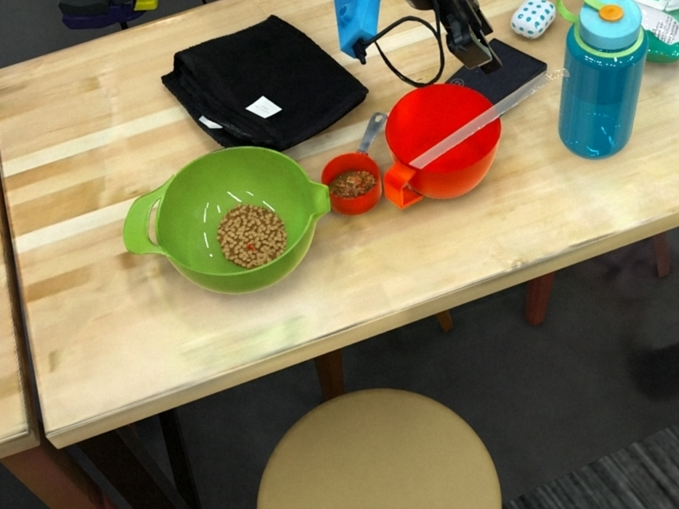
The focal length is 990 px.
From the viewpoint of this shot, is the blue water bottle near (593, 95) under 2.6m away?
yep
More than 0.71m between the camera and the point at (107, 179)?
yep
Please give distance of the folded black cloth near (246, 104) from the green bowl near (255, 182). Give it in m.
roughly 0.14m
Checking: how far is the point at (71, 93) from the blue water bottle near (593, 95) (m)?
roughly 0.73m
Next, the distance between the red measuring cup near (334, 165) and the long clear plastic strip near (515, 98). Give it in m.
roughly 0.24m
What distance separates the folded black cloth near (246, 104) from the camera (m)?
roughly 1.32m
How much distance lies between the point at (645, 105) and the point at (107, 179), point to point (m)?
roughly 0.71m
